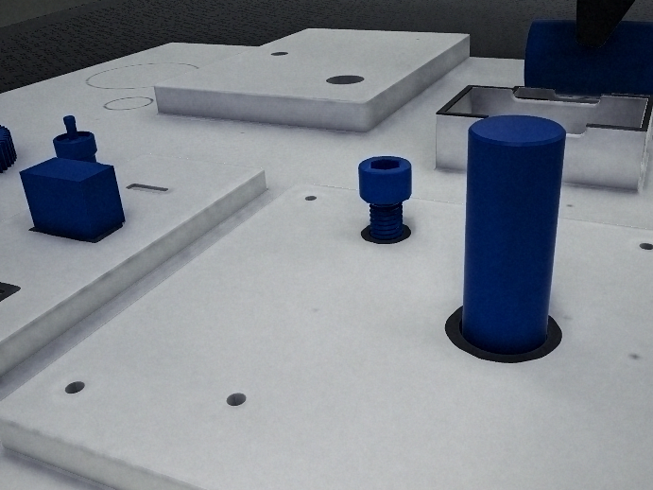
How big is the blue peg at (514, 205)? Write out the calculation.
Physical size: about 4.3 cm
Edges: (510, 354), (517, 115)
Size in pixels = sqrt((517 - 510)^2 + (354 - 115)^2) = 239 px
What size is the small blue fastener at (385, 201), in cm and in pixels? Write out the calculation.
Physical size: about 2.1 cm
Edges: (385, 156), (385, 240)
Size in pixels = 240 - 156 = 84 px
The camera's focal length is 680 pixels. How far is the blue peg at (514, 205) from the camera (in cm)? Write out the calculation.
Depth = focal length * physical size / size in pixels = 680 * 4.3 / 239 = 12.2 cm
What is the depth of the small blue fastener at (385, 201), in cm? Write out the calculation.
Depth = focal length * physical size / size in pixels = 680 * 2.1 / 84 = 17.0 cm
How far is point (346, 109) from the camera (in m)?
0.270
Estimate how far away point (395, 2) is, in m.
0.658
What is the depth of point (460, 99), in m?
0.243
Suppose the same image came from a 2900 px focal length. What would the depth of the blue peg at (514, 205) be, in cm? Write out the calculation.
Depth = focal length * physical size / size in pixels = 2900 * 4.3 / 239 = 52.2 cm
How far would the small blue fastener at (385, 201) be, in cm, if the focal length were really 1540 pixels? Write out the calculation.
Depth = focal length * physical size / size in pixels = 1540 * 2.1 / 84 = 38.5 cm
